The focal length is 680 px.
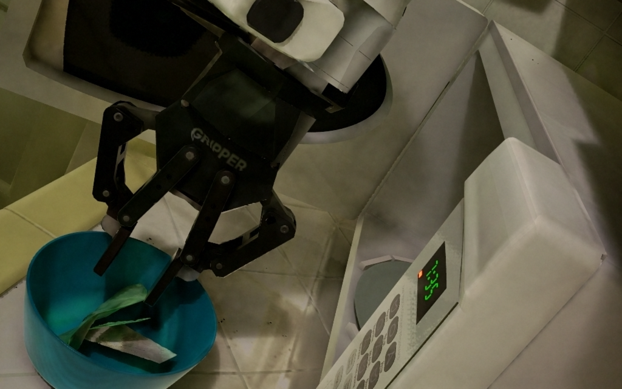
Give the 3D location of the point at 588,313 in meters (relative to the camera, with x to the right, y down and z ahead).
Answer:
(0.092, 0.039, 0.224)

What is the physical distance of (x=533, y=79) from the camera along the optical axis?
1.447 ft

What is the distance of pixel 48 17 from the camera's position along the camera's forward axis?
0.57 meters

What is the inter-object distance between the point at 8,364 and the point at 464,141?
17.29 inches

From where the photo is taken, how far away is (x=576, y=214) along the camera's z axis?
236 millimetres

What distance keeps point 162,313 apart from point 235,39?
201 mm

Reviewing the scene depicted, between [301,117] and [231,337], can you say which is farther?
[231,337]

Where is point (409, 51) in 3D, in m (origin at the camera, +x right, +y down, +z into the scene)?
(0.089, -0.129, 0.612)

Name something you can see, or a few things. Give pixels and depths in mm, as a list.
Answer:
- green packet (129, 338): 429 mm

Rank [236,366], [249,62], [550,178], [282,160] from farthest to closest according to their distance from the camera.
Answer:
[236,366] → [282,160] → [249,62] → [550,178]

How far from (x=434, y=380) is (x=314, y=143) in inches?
16.76

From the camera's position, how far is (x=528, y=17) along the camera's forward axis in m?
0.68

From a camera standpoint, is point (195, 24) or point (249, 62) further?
point (195, 24)

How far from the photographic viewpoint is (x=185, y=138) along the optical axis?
0.40 metres

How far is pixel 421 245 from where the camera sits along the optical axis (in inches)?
27.38

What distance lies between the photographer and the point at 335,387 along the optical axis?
32.0 centimetres

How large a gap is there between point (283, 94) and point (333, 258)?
13.20 inches

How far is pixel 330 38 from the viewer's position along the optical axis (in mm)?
355
